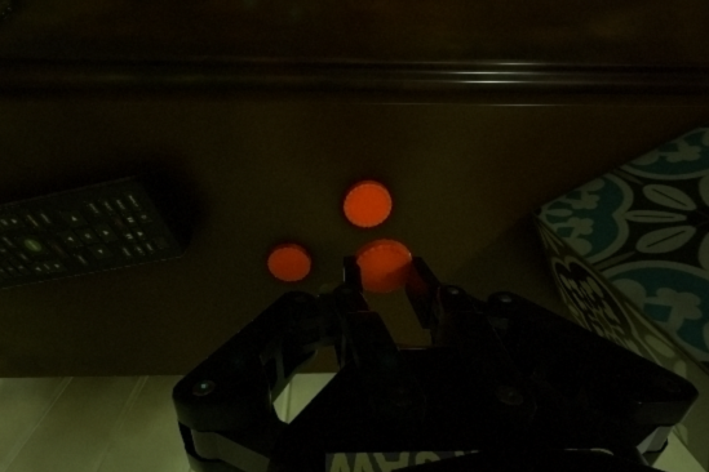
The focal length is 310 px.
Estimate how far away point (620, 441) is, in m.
0.068
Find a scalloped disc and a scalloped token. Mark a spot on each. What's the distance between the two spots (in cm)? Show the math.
Scalloped disc: pixel (381, 262), depth ≈ 16.1 cm
Scalloped token: pixel (377, 200), depth ≈ 20.4 cm
Gap in the image plane ≈ 4.0 cm
Depth gap = 20.4 - 16.1 = 4.3 cm
Total distance = sqrt(gap in the image plane^2 + depth gap^2) = sqrt(4.0^2 + 4.3^2) = 5.9 cm
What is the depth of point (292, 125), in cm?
18.1
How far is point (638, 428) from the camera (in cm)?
7.9
